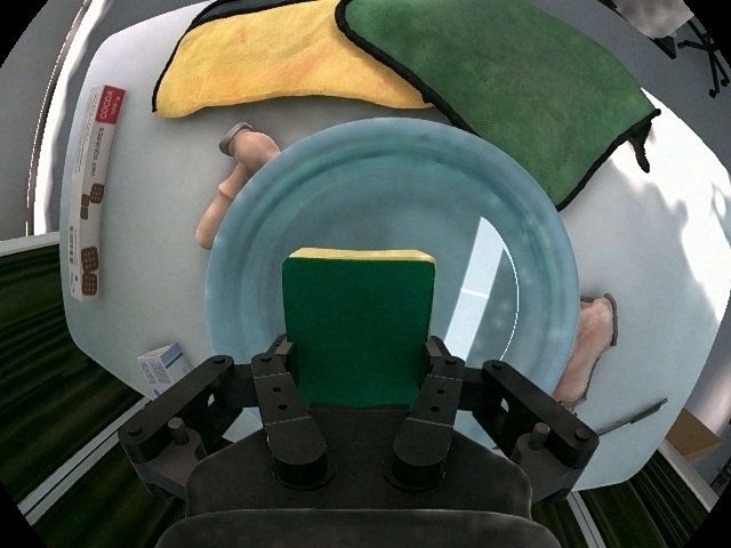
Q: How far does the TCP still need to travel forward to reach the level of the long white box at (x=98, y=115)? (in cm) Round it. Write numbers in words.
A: Twelve centimetres
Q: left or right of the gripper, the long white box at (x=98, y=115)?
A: Left
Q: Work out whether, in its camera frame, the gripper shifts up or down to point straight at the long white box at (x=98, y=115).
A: Up
